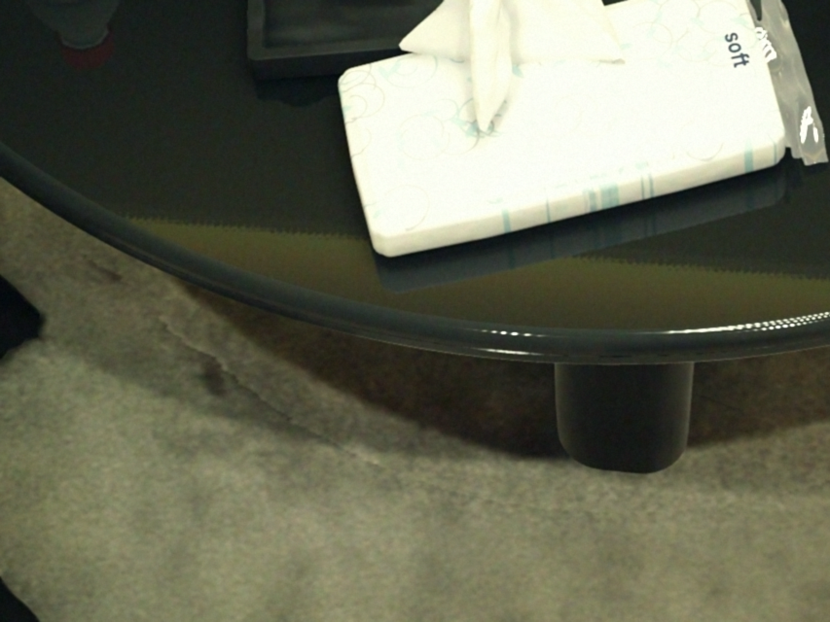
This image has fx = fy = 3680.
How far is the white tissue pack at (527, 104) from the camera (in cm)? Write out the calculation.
True span ≈ 22.2 cm
Endpoints: (348, 145), (797, 44)
Span in the image = √((797 - 348)² + (145 - 44)²) = 460 px
Depth = focal length × true span / span in the image = 3680 × 22.2 / 460 = 177.6 cm
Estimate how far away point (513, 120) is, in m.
1.72
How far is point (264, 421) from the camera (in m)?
2.17
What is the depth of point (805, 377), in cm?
215.9
